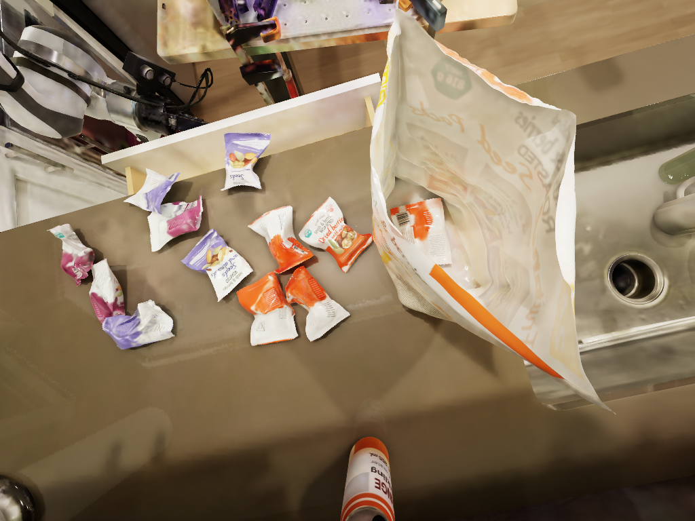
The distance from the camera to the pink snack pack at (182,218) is 43 cm.
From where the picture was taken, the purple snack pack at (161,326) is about 43 cm away.
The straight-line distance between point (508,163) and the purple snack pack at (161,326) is 52 cm.
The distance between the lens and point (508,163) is 21 cm.
